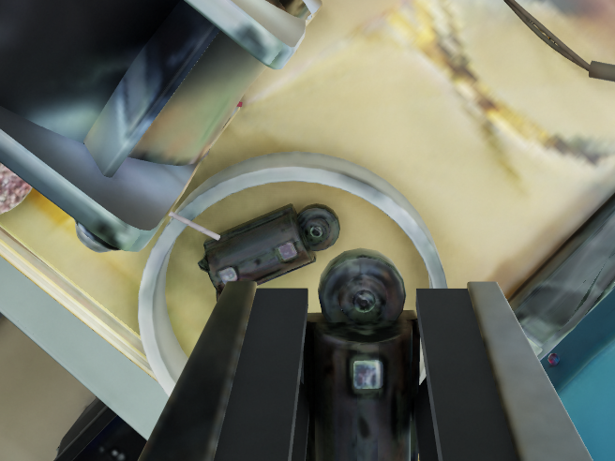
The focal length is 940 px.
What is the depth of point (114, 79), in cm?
14.7
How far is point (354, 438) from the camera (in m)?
0.132
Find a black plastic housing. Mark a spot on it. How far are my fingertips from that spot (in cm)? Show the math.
Where the fingertips would meet: at (361, 355), depth ≈ 13.8 cm
Black plastic housing: at (279, 234), depth ≈ 24.8 cm
Ahead = object depth - fingertip depth = 24.8 - 13.8 = 11.0 cm
Right of the fingertips ≈ -2.1 cm
Down from the fingertips ≈ -1.3 cm
Straight-line distance = √(ahead² + right² + down²) = √(11.0² + (-2.1)² + (-1.3)²) = 11.3 cm
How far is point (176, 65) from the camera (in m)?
0.141
